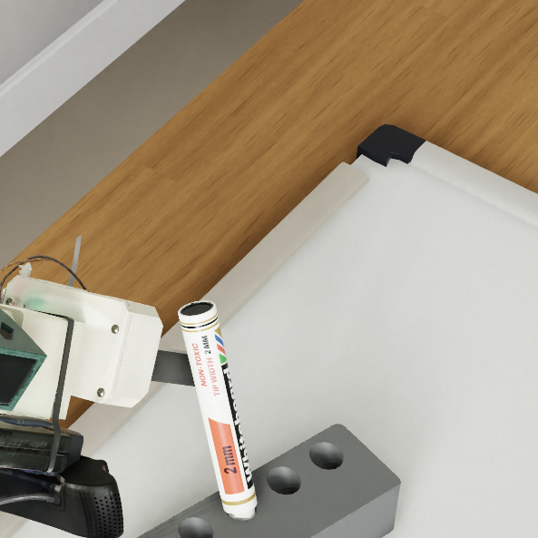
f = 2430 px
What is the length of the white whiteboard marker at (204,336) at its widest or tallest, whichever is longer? 10.8 cm
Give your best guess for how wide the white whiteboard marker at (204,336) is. 1.6 cm
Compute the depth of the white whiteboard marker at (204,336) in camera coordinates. 109.3 cm
